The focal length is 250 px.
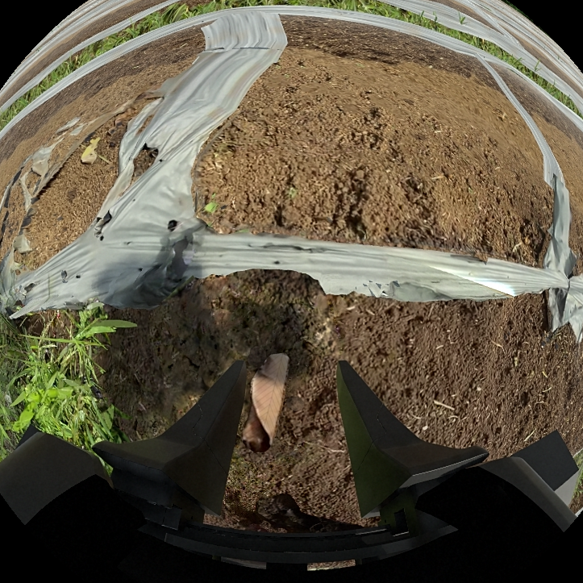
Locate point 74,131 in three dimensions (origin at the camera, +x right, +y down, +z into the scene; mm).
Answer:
(-348, -255, 225)

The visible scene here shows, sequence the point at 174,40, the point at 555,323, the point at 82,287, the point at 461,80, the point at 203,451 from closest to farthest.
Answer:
1. the point at 203,451
2. the point at 82,287
3. the point at 555,323
4. the point at 461,80
5. the point at 174,40

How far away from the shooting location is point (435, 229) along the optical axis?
0.198 metres

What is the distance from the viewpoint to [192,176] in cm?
22.2

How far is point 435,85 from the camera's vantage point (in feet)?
0.857

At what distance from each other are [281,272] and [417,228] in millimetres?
131

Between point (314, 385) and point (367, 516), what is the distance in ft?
0.453

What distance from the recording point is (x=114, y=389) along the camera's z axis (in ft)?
0.624

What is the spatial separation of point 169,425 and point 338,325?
18.0 cm

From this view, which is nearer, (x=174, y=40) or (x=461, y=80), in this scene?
(x=461, y=80)

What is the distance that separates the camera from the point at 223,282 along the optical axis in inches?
8.30

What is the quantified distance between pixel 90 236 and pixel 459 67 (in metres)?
0.696

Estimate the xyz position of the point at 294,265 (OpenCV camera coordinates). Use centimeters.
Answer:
(0.2, -2.0, 18.9)

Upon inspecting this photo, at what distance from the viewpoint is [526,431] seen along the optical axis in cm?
17.9

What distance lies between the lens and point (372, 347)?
20.9 centimetres

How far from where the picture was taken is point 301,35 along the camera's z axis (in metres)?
0.281

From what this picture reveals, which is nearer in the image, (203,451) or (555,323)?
(203,451)
